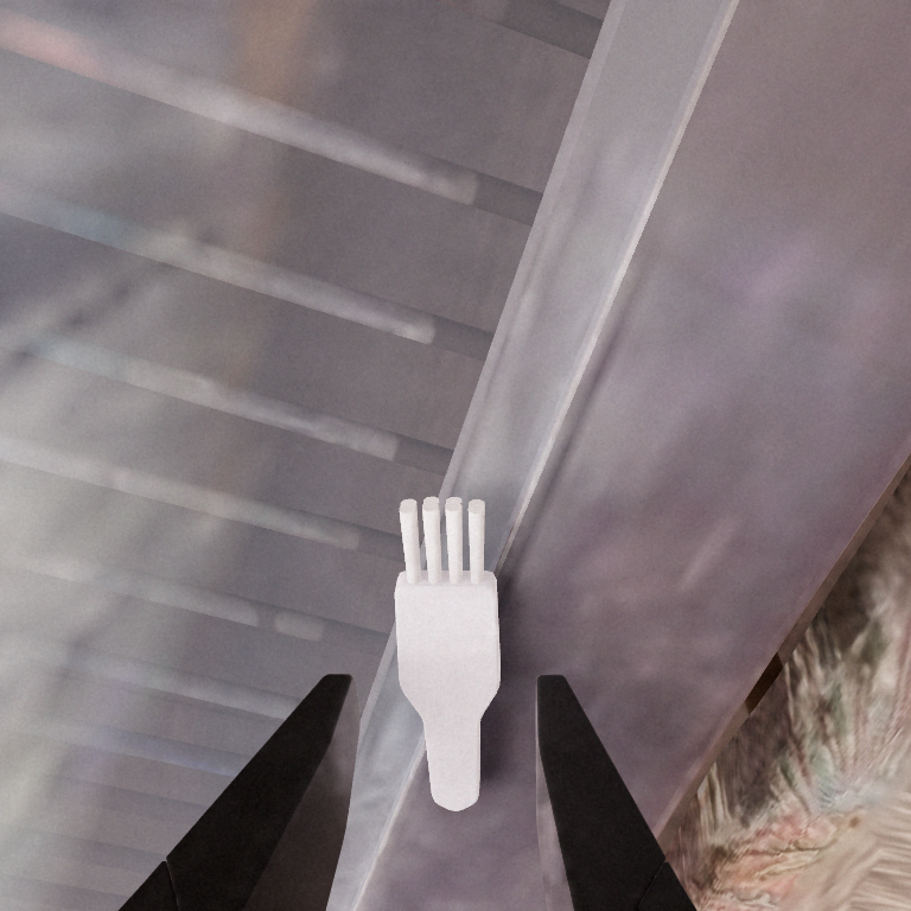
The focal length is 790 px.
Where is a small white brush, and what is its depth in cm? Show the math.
Location: (443, 610)
Endpoints: (397, 656), (499, 651)
Apparent span = sqrt((499 - 397)^2 + (656 - 651)^2) = 102 px
Physical span ≈ 1.5 cm
Depth = focal length * physical span / apparent span = 790 * 1.5 / 102 = 11.6 cm
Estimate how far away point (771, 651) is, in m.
0.124
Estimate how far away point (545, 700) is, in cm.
10.7
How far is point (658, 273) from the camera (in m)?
0.094
